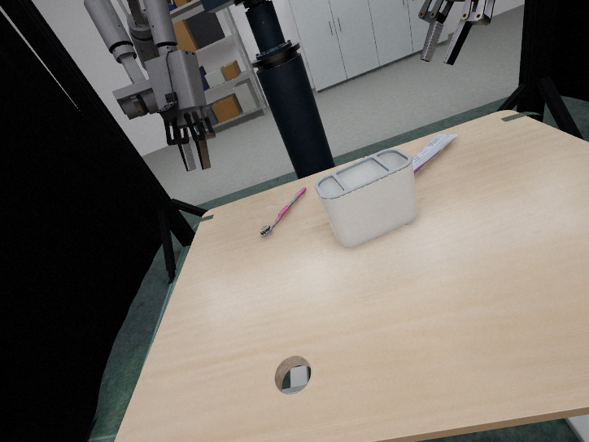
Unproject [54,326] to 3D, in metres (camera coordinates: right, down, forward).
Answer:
(-1.024, 0.447, 1.251)

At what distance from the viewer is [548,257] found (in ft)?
1.246

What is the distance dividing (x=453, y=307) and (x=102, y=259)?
5.757 feet

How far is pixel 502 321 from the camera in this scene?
338mm

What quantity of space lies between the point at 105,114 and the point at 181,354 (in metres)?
1.435

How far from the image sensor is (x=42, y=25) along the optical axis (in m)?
1.244

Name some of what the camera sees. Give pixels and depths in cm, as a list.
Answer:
- white toothbrush holder (374, 186): 45.6 cm
- white toothpaste tube (433, 146): 63.7 cm
- pink toothbrush (267, 229): 63.2 cm

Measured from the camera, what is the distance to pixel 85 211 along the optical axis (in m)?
1.616

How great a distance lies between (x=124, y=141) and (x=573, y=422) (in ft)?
6.312

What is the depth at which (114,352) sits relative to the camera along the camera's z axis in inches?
54.44

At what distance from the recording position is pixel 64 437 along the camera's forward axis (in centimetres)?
104.0

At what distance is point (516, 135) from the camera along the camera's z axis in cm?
60.9

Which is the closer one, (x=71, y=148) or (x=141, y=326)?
(x=141, y=326)

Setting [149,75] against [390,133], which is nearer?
[149,75]

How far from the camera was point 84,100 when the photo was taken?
1380 millimetres

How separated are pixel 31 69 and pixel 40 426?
1699 millimetres

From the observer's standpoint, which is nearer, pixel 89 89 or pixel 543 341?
pixel 543 341

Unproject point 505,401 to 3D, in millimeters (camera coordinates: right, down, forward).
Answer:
(199, 170, 281)
